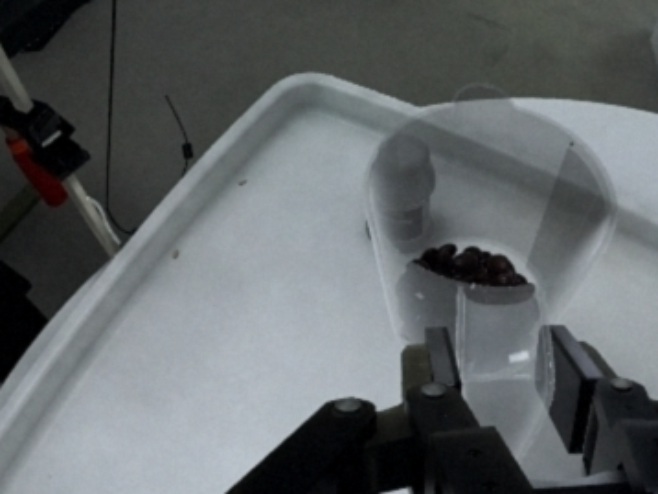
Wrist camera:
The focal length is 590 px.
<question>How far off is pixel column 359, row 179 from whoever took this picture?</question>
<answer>~40.2 cm.</answer>
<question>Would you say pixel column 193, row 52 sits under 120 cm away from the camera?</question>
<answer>No.</answer>
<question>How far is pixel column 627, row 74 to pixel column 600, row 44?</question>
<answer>~15.7 cm.</answer>
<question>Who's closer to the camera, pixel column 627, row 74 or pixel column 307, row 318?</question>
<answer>Pixel column 307, row 318.</answer>
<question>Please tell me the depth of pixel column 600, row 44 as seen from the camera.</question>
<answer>~168.3 cm.</answer>
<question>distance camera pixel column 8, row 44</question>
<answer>~27.5 cm.</answer>
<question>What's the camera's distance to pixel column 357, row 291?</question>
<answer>~34.9 cm.</answer>
